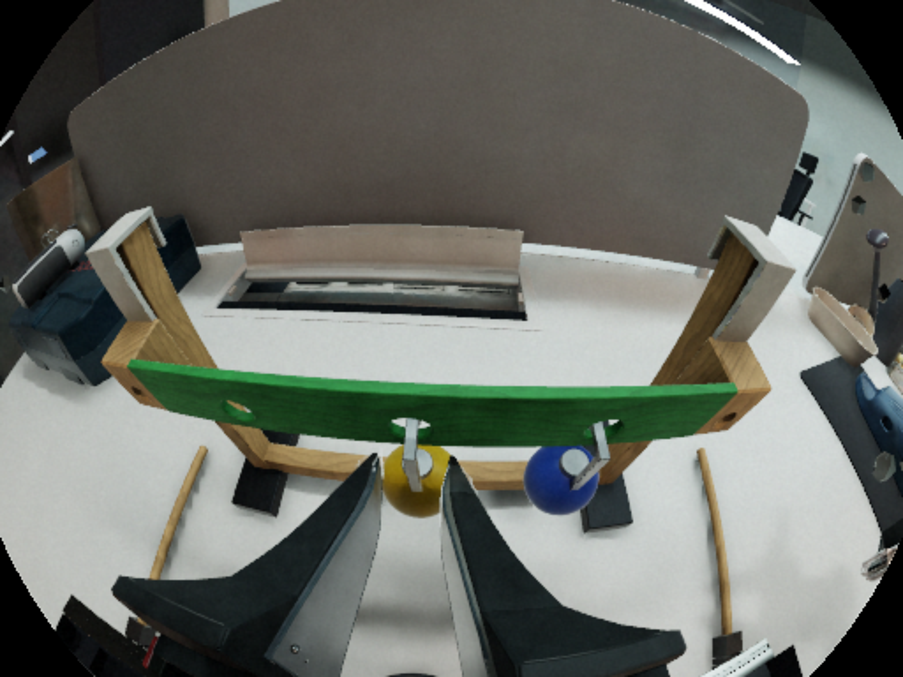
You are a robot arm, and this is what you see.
Looking at the compartment lid, how wide is it? Give it in cm. A rough figure will do. Say it as you would aloud. seven centimetres
Tell me how far into the scene the beige oval container sits, measured from the camera. Give it in cm. A rough figure will do. Say it as you would aloud. thirty-two centimetres
